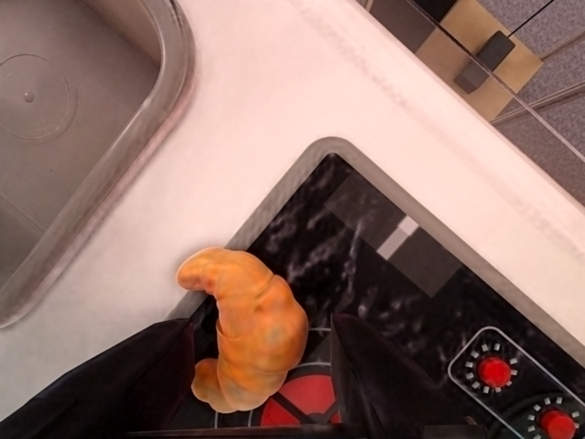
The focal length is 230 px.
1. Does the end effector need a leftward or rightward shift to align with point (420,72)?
right
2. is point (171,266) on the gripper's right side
no
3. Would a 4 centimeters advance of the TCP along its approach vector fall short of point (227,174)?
no
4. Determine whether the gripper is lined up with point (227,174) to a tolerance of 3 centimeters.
no
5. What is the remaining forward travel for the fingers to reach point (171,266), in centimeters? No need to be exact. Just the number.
2
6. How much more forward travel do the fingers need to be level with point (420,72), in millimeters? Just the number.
18
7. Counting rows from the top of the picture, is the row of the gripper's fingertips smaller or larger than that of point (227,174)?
larger
